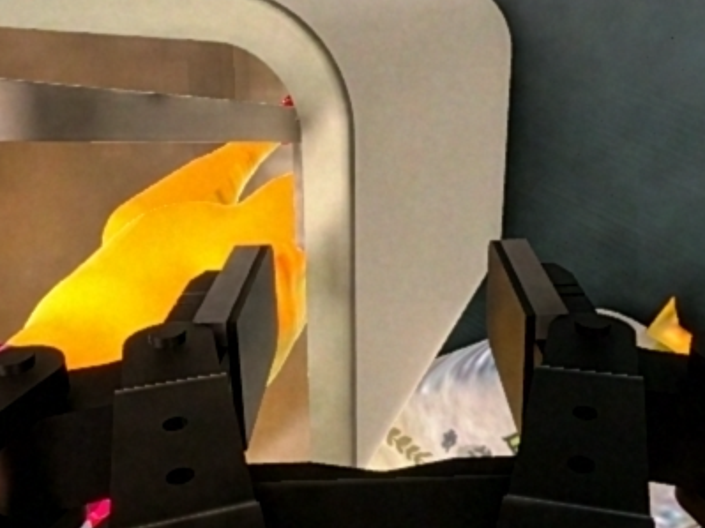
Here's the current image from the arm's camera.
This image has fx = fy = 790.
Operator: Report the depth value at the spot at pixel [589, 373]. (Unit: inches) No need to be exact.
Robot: Its depth is about 3 inches.
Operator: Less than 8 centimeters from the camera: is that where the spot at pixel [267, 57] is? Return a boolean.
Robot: False
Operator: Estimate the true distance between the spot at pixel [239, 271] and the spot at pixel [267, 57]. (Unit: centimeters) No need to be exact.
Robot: Around 5 centimeters, point to point.
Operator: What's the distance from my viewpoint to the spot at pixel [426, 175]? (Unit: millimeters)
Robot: I'd estimate 216 millimeters.
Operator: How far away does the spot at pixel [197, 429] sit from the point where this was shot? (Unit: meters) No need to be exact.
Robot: I'd estimate 0.08 meters.
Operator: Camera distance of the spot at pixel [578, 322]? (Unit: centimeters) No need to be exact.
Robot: Somewhere near 11 centimeters.
